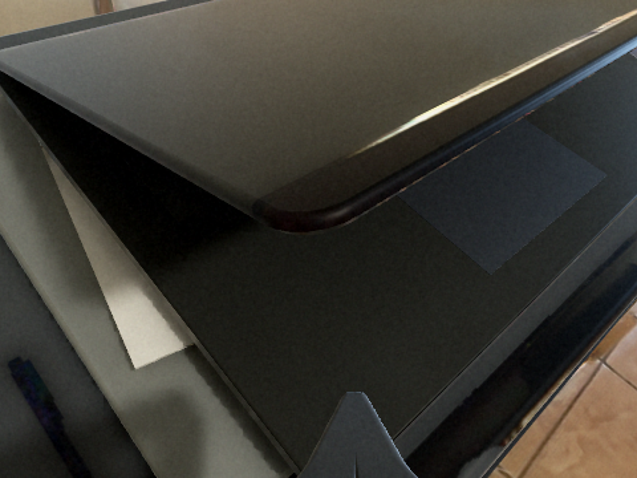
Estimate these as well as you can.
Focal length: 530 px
From fingertips to point [599, 128], what's the distance, in mm? Reply in plain English.
Answer: My estimate: 255 mm.
if the hand moves 100 mm straight ahead, does it still fall short of point [426, 380]
Answer yes or no.
Answer: No
What's the lateral misalignment of point [45, 138] relative to the jaws, in mm? Reply in plain English.
Answer: 131 mm to the left, roughly.
Is point [45, 138] still farther away than 350 mm along the line the tool tip is pointing? Answer yes or no.
Answer: No
How far sideways must you move the gripper to be aligned with point [426, 380], in mm? Reply in plain English.
Answer: Maybe 24 mm to the right.
